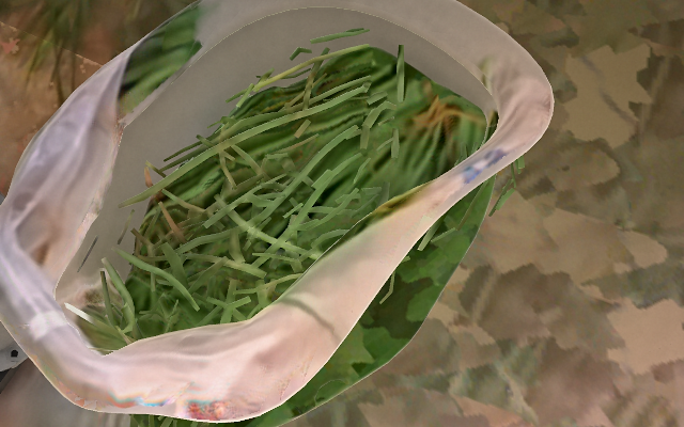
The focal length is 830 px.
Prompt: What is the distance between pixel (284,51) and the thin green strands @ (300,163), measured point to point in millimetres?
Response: 125

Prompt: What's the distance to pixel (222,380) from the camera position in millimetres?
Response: 514

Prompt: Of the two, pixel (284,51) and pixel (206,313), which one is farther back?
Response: pixel (284,51)

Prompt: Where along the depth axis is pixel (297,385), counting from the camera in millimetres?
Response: 534

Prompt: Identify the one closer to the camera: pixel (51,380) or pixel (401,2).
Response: pixel (51,380)

